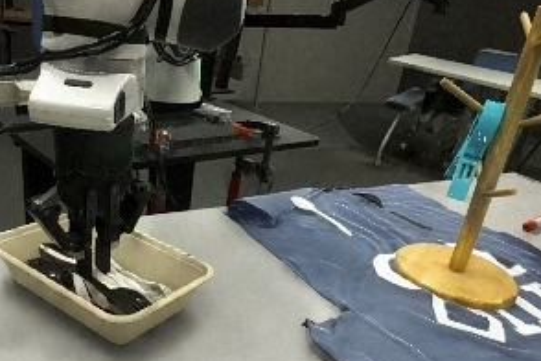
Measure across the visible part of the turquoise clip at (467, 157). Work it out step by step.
Actual size ≈ 12.1 cm
Edge pixels: (450, 196), (493, 101)
Apparent size = √((493 - 450)² + (196 - 101)²) = 104 px
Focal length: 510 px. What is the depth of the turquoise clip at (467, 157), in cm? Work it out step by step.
Distance from the camera = focal length × actual size / apparent size = 510 × 12.1 / 104 = 59.3 cm
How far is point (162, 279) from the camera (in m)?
0.590
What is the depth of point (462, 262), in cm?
69.2
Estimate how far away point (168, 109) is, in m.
1.061
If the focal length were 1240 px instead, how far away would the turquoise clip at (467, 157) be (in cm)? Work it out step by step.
Distance from the camera = focal length × actual size / apparent size = 1240 × 12.1 / 104 = 144.3 cm
